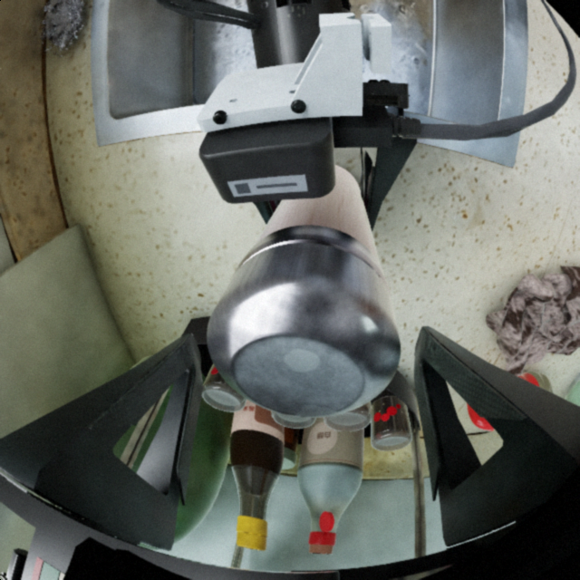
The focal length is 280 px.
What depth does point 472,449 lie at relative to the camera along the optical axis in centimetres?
7.1

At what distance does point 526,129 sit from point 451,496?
28.1cm

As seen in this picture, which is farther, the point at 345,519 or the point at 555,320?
the point at 345,519

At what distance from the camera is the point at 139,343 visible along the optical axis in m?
0.393

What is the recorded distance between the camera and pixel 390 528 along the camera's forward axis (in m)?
0.324

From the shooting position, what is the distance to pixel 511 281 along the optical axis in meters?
0.247

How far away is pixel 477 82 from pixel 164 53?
0.361m

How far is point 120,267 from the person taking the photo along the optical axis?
311 millimetres

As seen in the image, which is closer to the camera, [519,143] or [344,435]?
[519,143]

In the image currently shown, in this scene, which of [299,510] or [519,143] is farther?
[299,510]

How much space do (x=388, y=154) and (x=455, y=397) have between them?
39.9 cm

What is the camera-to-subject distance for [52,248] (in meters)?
0.243

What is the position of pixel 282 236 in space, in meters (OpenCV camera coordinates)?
(-0.003, -0.018, 0.092)

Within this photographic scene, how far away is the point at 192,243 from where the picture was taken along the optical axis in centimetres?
27.8

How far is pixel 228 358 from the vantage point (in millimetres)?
79

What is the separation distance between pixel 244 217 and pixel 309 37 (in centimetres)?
17.5

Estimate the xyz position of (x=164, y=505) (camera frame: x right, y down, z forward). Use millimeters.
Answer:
(-40, 69, 66)
